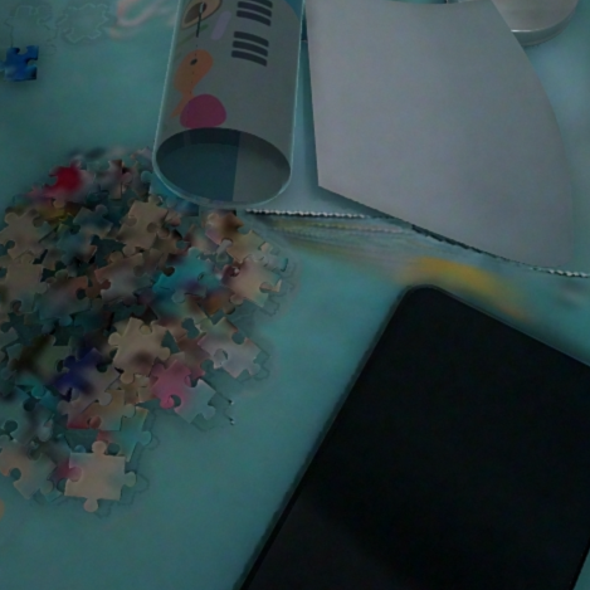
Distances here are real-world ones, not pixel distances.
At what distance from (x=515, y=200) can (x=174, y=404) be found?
0.142m

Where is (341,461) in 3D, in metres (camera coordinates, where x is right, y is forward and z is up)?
(0.014, 0.206, -0.051)

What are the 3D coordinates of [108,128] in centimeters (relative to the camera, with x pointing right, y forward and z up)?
(-7.6, 26.6, 6.8)

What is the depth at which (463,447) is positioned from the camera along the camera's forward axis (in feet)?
0.679

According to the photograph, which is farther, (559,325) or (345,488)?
(559,325)

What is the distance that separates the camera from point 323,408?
0.732ft

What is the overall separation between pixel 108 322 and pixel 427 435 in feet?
0.375

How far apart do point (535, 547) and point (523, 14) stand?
0.202 meters

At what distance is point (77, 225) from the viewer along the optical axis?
0.820 ft

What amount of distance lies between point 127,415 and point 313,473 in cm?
6.4

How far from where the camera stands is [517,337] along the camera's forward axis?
8.61 inches

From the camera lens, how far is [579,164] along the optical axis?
0.254 meters

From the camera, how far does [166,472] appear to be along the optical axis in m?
0.217

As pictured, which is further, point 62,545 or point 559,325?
point 559,325

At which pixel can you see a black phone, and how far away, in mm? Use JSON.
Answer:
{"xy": [420, 445], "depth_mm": 207}

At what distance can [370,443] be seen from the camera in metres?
0.208

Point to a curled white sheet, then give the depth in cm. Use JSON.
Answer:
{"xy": [450, 127], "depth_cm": 24.9}

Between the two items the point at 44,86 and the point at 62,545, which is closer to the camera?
the point at 62,545

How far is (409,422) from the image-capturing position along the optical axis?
8.27 inches
